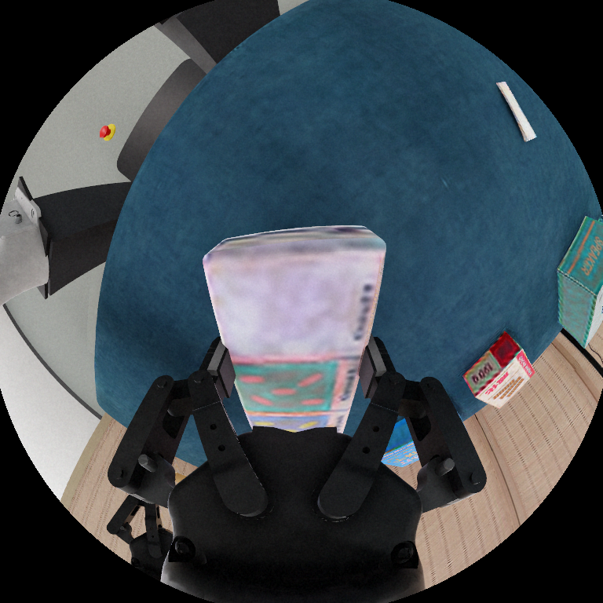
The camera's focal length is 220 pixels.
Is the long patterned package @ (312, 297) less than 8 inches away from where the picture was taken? Yep
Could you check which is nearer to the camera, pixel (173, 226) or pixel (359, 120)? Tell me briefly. Pixel (359, 120), it seems.
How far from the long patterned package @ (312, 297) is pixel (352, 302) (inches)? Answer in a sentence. I get 0.7 inches.
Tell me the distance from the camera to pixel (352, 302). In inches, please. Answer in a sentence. It's about 3.7 inches away.
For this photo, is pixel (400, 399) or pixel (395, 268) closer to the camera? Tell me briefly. Closer: pixel (400, 399)
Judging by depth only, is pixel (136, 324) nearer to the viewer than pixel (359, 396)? Yep
